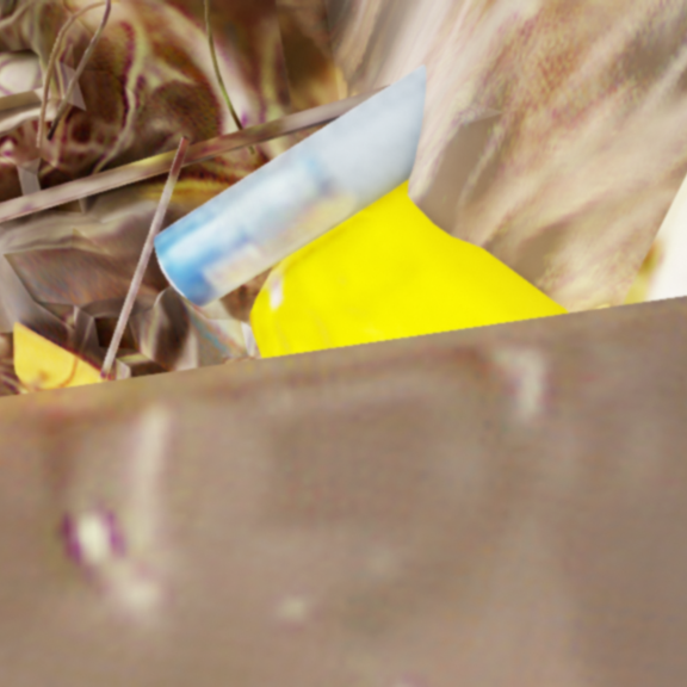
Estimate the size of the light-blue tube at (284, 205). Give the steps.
Real size ≈ 13.7 cm
Endpoints: (167, 280), (423, 117)
Size in pixels = √((423 - 167)² + (280 - 117)²) = 303 px
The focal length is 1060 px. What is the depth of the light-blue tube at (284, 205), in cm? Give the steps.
Depth = focal length × real size / size in pixels = 1060 × 13.7 / 303 = 47.9 cm
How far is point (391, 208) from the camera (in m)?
0.488
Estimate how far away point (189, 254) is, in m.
0.475
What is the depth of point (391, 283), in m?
0.494
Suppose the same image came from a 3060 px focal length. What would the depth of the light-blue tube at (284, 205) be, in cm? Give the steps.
Depth = focal length × real size / size in pixels = 3060 × 13.7 / 303 = 138.4 cm
